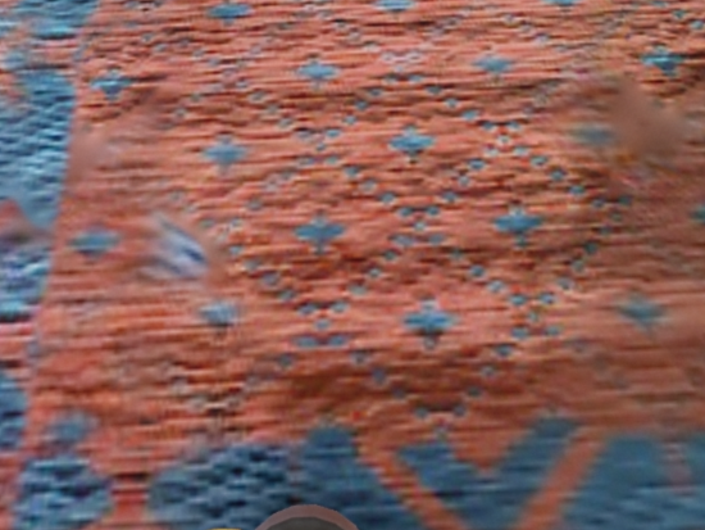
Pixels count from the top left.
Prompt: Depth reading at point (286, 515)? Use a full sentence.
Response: The estimated depth of point (286, 515) from the camera is 87 mm.

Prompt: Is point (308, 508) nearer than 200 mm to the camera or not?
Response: Yes.

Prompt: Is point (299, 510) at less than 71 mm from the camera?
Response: No.

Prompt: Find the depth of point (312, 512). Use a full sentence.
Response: The distance from the camera to point (312, 512) is 87 mm.

